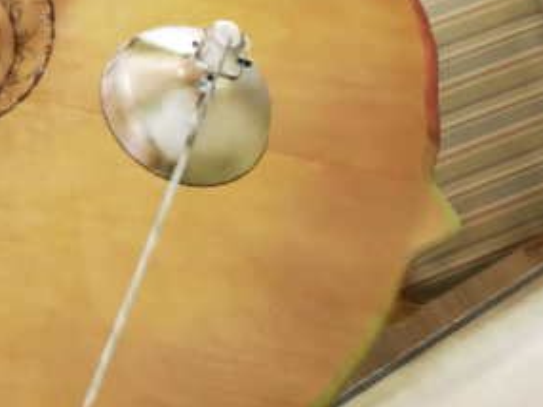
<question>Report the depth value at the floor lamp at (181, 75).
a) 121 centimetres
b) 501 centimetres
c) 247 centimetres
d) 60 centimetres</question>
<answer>c) 247 centimetres</answer>
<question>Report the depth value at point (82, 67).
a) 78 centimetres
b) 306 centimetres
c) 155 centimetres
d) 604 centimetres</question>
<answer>b) 306 centimetres</answer>
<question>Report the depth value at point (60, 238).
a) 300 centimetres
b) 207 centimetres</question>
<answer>a) 300 centimetres</answer>
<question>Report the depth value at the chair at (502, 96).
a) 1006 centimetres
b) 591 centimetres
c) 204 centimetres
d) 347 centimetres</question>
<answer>d) 347 centimetres</answer>
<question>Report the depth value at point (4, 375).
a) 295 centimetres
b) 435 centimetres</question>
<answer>a) 295 centimetres</answer>
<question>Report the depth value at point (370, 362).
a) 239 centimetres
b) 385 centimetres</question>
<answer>b) 385 centimetres</answer>
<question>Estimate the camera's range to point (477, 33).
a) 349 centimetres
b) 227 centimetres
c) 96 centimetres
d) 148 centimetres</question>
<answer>a) 349 centimetres</answer>
